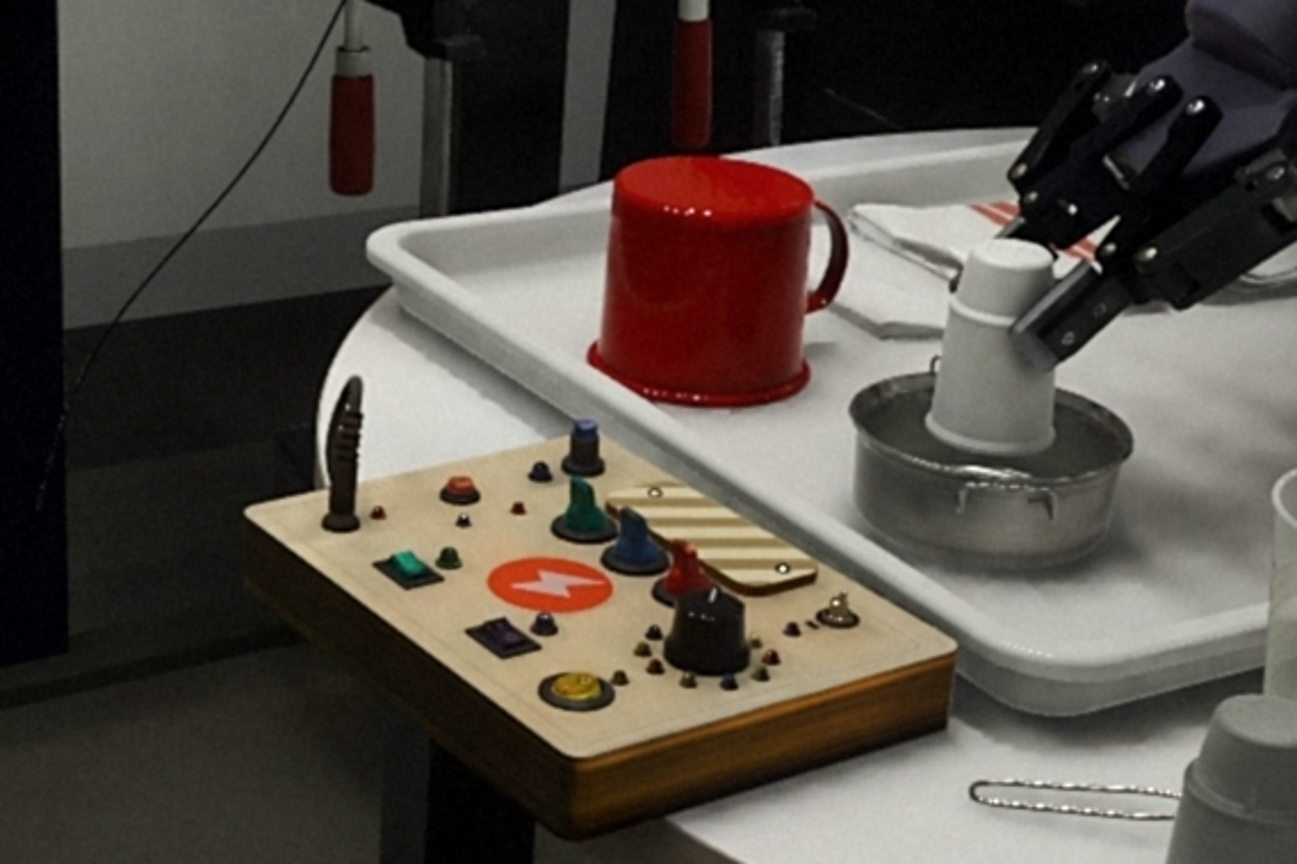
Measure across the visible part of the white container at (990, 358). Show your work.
Actual span ≈ 7.6 cm
Opposite edges: (990, 239), (990, 455)
Span in the image = 455 - 239 = 216 px
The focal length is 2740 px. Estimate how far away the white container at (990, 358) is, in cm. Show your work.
Depth = focal length * actual span / span in the image = 2740 * 7.6 / 216 = 96.4 cm
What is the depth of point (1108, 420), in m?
0.99
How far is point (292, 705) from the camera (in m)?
2.39
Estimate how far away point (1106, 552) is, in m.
0.97
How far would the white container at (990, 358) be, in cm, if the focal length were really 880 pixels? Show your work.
Depth = focal length * actual span / span in the image = 880 * 7.6 / 216 = 31.0 cm
